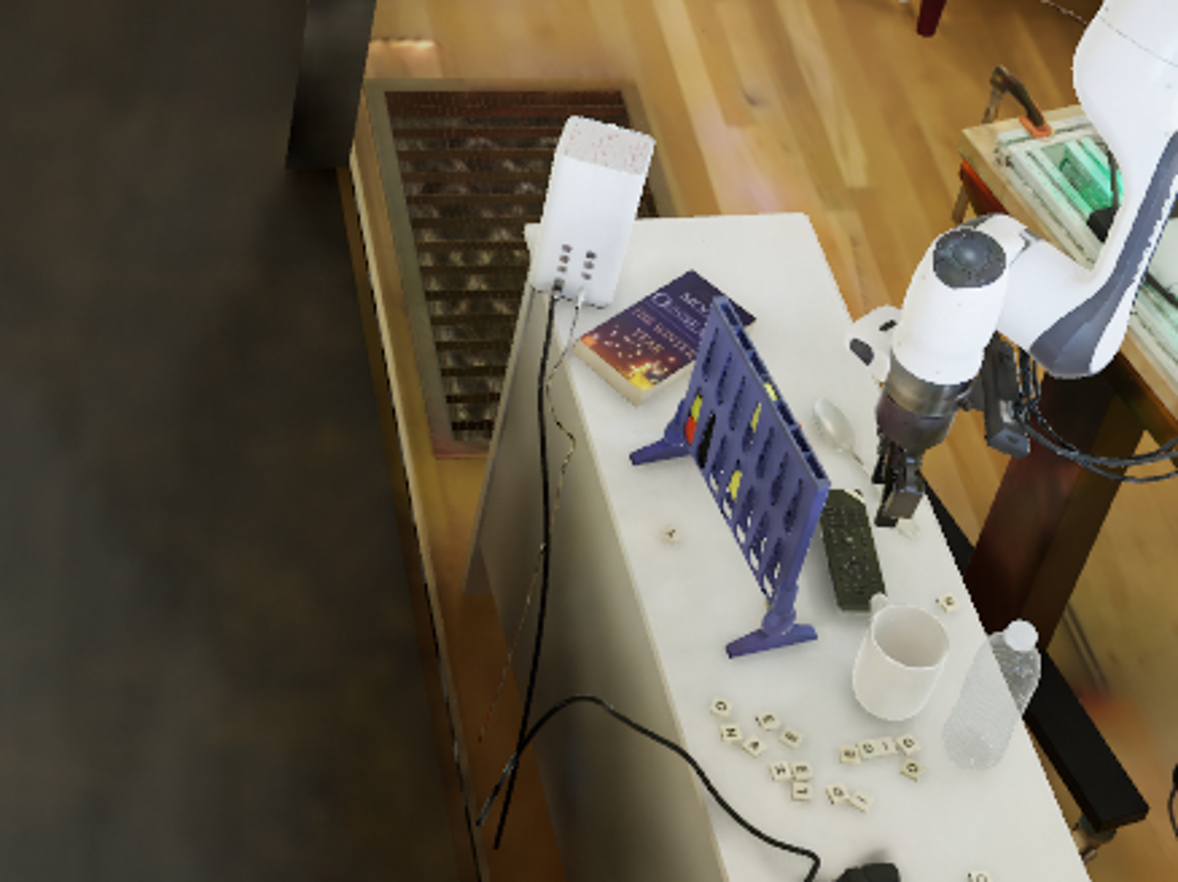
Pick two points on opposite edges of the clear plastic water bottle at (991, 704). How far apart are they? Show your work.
Real size ≈ 6.3 cm
Edge pixels: (960, 690), (1020, 717)
Apparent size = √((1020 - 960)² + (717 - 690)²) = 66 px
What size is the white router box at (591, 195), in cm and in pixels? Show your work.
Real size ≈ 21.1 cm
Edge pixels: (565, 298), (610, 126)
Apparent size = √((610 - 565)² + (298 - 126)²) = 178 px
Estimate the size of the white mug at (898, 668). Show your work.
Real size ≈ 11.4 cm
Edge pixels: (886, 717), (915, 605)
Apparent size = √((915 - 886)² + (717 - 605)²) = 116 px
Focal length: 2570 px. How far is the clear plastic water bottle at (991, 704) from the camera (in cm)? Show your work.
Depth = focal length · real size / apparent size = 2570 · 6.3 / 66 = 245.3 cm
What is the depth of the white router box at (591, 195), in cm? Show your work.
Depth = focal length · real size / apparent size = 2570 · 21.1 / 178 = 304.6 cm
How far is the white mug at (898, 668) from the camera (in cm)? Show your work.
Depth = focal length · real size / apparent size = 2570 · 11.4 / 116 = 252.6 cm
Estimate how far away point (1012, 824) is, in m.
2.512
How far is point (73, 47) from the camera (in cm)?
410.3
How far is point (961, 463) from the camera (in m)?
3.724
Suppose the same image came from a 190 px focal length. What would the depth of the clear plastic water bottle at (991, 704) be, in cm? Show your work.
Depth = focal length · real size / apparent size = 190 · 6.3 / 66 = 18.1 cm
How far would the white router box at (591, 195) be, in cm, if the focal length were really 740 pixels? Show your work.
Depth = focal length · real size / apparent size = 740 · 21.1 / 178 = 87.7 cm
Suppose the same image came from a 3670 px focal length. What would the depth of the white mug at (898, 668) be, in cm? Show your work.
Depth = focal length · real size / apparent size = 3670 · 11.4 / 116 = 360.7 cm
